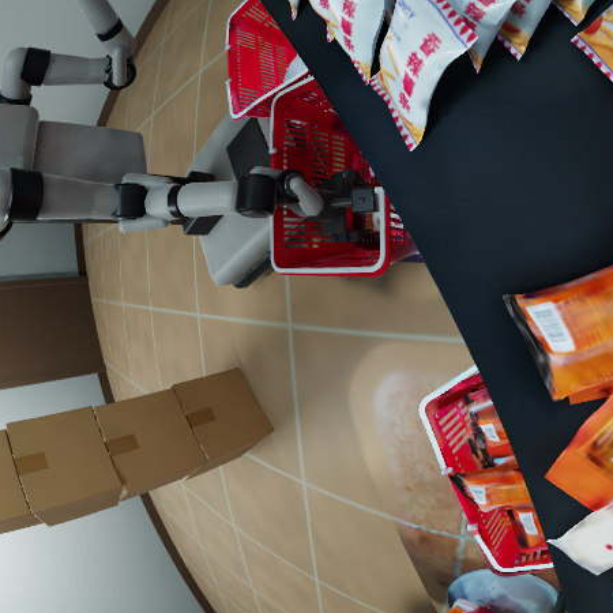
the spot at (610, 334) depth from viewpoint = 0.183 m
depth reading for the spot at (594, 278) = 0.198 m
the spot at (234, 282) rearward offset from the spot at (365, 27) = 0.860 m
